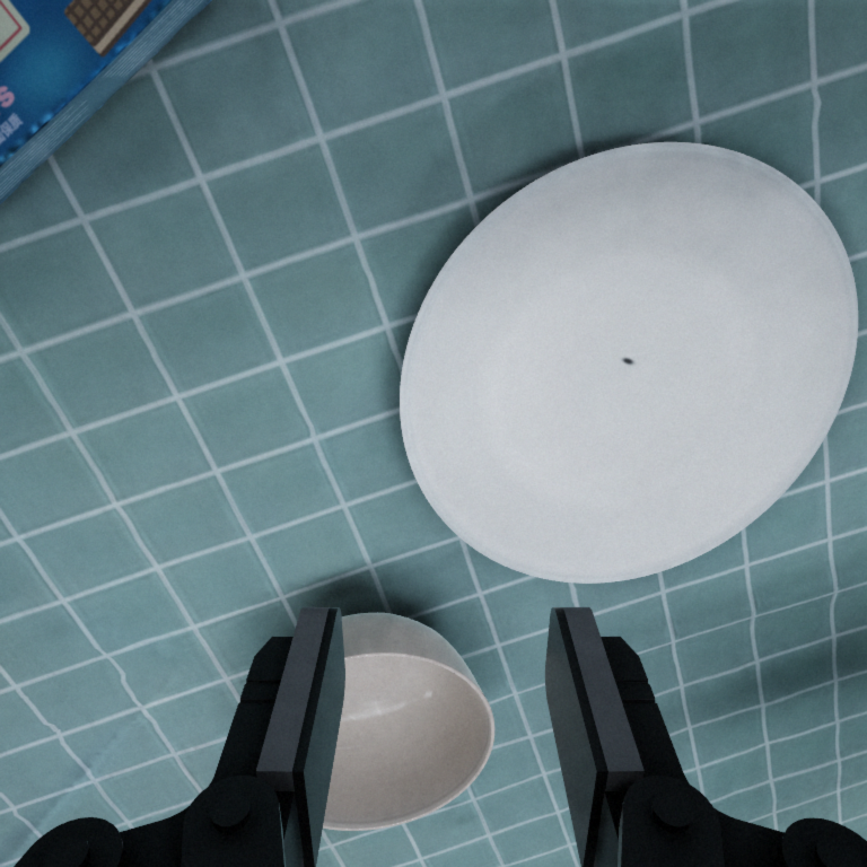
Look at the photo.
Input: Do the fingers need to come up or go down in the wrist cam's view to aim at point [616, 296]?
Output: Looks like up.
Input: Compute the x-y correction (gripper frame, no approach) needed to point the gripper at the white plate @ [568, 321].
Output: 5.6 centimeters right and 0.4 centimeters up, then it's aligned.
Input: Please report the up or down distance, in the wrist camera image, between the gripper's pointing line and point [665, 26].
Output: Approximately 11.5 centimeters up.
Input: Should the TCP slide left or right to align with point [616, 296]?
Output: Right, no doubt.
Input: What is the distance that the fingertips are from point [716, 476]?
Output: Around 25.8 centimeters, I'd say.
Input: is the gripper right of point [665, 26]
True or false?
Output: False.
